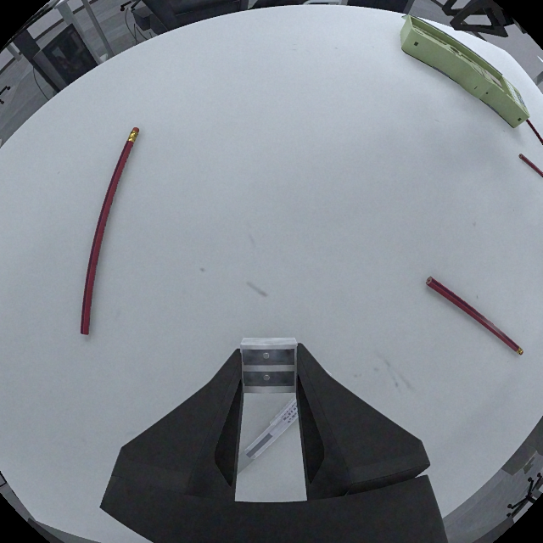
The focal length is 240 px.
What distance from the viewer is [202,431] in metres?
0.049

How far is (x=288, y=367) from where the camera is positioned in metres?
0.102

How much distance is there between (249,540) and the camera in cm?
2.4

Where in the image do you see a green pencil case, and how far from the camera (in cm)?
(421,48), 19.1 cm

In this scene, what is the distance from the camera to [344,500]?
29mm

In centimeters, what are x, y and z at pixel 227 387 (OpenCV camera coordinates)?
(-1.4, 3.8, 7.2)

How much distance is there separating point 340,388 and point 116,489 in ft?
0.215

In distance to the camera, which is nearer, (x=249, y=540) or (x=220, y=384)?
(x=249, y=540)

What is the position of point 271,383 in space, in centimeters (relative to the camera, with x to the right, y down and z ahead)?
(0.0, 5.1, 10.1)

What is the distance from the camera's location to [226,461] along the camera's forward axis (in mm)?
74

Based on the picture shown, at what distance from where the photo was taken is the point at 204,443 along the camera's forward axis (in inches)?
1.78

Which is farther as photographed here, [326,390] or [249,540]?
[326,390]

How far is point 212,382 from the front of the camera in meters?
0.075

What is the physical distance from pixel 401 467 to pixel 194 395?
0.060m

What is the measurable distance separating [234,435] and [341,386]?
0.051 meters

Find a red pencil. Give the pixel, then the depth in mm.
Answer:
(448,293), 166 mm

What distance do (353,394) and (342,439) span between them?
20 mm

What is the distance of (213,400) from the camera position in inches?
2.52

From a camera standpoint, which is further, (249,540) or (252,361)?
(252,361)

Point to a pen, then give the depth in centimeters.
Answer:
[247,454], 14.5 centimeters

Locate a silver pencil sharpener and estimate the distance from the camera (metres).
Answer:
(277,373), 0.101 metres
